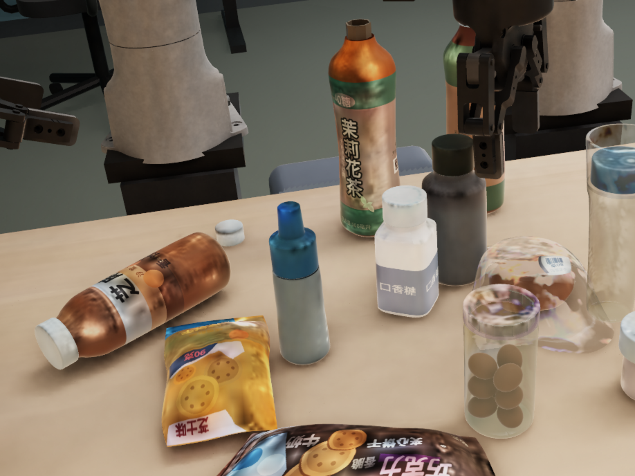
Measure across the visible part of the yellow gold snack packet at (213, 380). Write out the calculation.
Real size: about 8.3 cm
Endpoints: (166, 385), (270, 375)
Size in pixels = sqrt((270 - 166)^2 + (385 - 375)^2) = 104 px
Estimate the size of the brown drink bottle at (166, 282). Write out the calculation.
Real size: about 15.9 cm
Endpoints: (71, 335), (225, 251)
Size in pixels = sqrt((225 - 71)^2 + (335 - 251)^2) = 175 px
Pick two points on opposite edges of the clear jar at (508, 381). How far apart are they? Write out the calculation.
Real size: about 5.1 cm
Endpoints: (464, 380), (535, 382)
Size in pixels = sqrt((535 - 464)^2 + (382 - 380)^2) = 71 px
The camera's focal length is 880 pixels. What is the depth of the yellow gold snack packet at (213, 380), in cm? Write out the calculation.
Distance = focal length * real size / size in pixels = 880 * 8.3 / 104 = 70.2 cm
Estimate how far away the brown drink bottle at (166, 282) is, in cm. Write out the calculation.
Distance = focal length * real size / size in pixels = 880 * 15.9 / 175 = 80.0 cm
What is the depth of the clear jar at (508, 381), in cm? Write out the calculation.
Distance = focal length * real size / size in pixels = 880 * 5.1 / 71 = 63.2 cm
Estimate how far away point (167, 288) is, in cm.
77.9
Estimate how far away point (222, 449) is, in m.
0.660
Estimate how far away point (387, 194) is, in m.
0.756
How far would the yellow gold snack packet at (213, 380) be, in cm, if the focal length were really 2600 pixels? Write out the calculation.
Distance = focal length * real size / size in pixels = 2600 * 8.3 / 104 = 207.5 cm
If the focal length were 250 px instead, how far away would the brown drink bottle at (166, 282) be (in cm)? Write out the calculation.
Distance = focal length * real size / size in pixels = 250 * 15.9 / 175 = 22.7 cm
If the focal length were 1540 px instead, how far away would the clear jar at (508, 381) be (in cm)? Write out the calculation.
Distance = focal length * real size / size in pixels = 1540 * 5.1 / 71 = 110.6 cm
